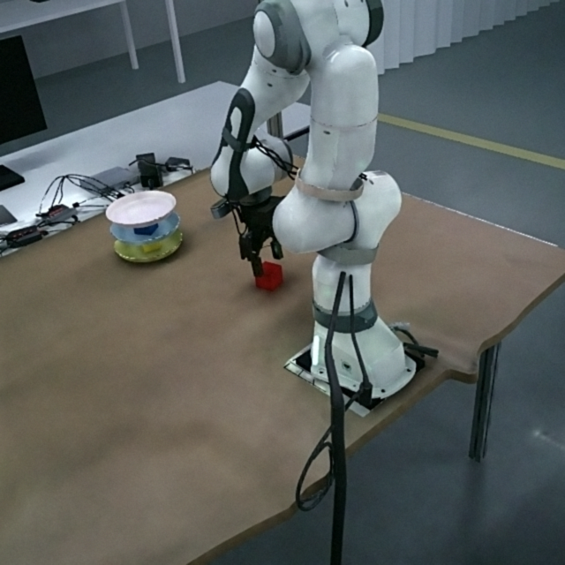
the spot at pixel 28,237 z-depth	1.9 m
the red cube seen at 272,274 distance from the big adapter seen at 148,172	0.8 m
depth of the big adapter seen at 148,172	2.2 m
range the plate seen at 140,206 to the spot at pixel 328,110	0.9 m
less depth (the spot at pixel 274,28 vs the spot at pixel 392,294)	the spot at pixel 274,28
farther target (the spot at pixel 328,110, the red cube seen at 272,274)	the red cube seen at 272,274
